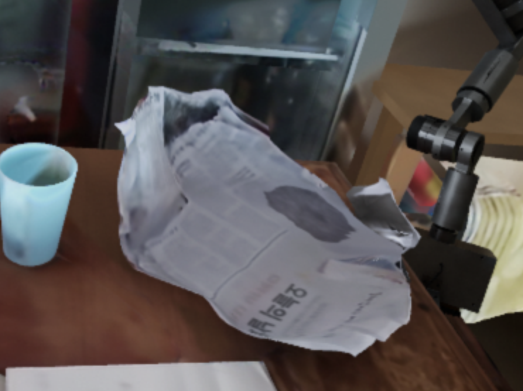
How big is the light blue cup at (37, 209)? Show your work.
Actual size ≈ 12.7 cm
Edge pixels: (37, 142), (37, 265)
Apparent size = 265 − 142 = 123 px
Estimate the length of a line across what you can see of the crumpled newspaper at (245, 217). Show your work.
Actual size ≈ 33.3 cm
Edge pixels: (124, 151), (411, 309)
Apparent size = √((411 − 124)² + (309 − 151)²) = 328 px
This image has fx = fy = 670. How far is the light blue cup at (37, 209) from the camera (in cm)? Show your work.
Distance from the camera = focal length × actual size / apparent size = 670 × 12.7 / 123 = 69.2 cm
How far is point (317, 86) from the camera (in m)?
1.649
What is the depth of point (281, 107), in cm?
167.5
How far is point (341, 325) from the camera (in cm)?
65.3
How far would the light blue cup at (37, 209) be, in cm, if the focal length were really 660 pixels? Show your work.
Distance from the camera = focal length × actual size / apparent size = 660 × 12.7 / 123 = 68.1 cm
